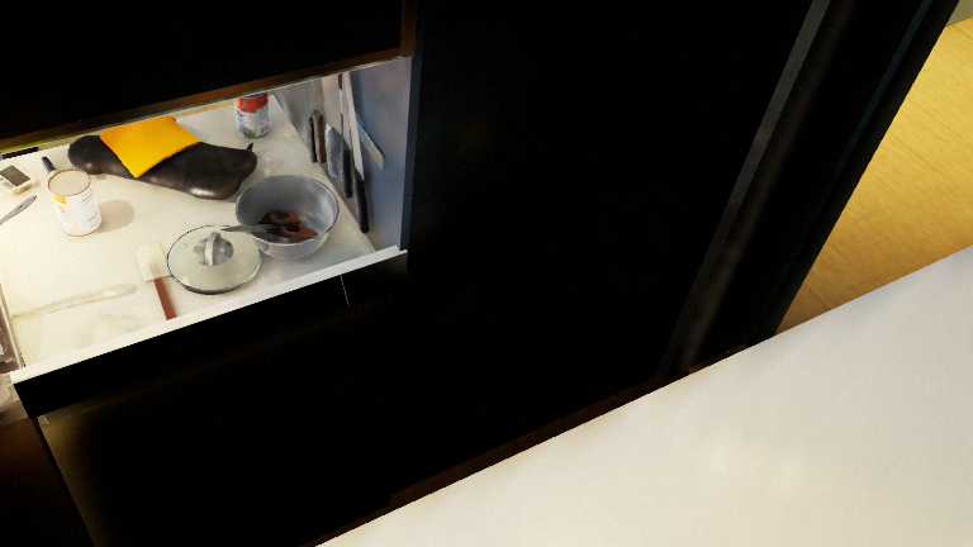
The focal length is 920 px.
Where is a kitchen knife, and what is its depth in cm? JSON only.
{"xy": [349, 186], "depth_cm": 181.9}
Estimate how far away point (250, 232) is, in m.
1.73
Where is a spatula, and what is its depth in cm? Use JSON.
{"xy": [156, 260], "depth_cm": 175.1}
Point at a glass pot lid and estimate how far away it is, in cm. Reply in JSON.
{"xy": [203, 264], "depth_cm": 172.8}
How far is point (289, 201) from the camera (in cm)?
187.7
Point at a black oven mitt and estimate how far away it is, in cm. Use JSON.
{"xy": [198, 171], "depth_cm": 187.1}
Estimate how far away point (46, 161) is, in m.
1.88
